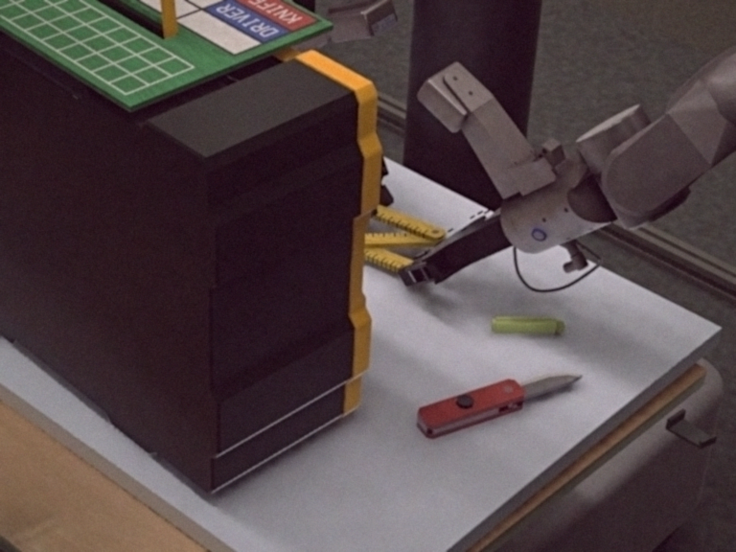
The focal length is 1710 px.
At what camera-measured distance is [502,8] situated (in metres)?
1.658

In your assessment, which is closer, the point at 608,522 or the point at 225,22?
the point at 225,22

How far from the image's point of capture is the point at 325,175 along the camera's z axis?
47.36 inches

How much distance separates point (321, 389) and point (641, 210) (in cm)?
28.2

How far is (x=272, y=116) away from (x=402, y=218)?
436mm

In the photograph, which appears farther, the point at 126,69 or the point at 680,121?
the point at 680,121

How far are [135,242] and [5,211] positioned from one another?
180 millimetres

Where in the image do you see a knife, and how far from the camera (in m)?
(449, 408), 1.385 m

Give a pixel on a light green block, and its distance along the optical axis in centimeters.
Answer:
[523, 328], 149.3 centimeters

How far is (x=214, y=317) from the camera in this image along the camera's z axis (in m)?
1.198

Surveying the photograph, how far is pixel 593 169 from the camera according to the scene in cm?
134.8

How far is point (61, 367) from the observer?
1396mm

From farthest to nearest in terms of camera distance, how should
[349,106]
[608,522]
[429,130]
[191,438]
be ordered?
[608,522]
[429,130]
[191,438]
[349,106]

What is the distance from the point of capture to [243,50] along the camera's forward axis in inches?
48.51

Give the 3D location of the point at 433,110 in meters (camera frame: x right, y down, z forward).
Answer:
(0.054, -0.137, 1.415)

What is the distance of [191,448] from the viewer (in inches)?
50.78

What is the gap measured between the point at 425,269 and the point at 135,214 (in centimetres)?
34.5

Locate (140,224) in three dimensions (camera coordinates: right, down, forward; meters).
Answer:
(-0.162, -0.037, 1.216)

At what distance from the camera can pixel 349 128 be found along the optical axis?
3.972 ft
